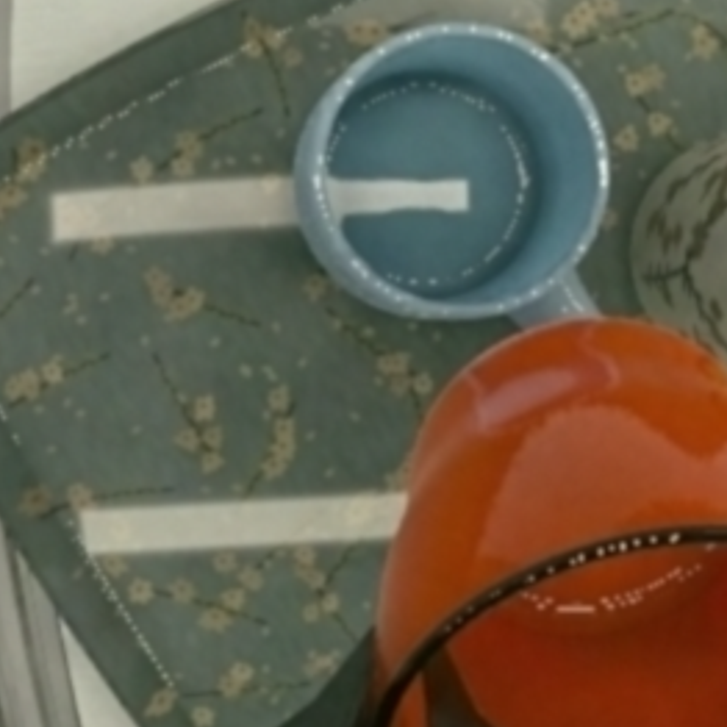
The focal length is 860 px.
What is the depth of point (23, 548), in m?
0.319
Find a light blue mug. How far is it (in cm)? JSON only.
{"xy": [503, 178], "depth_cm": 32.2}
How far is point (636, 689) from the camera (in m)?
0.185
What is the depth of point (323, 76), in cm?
30.6
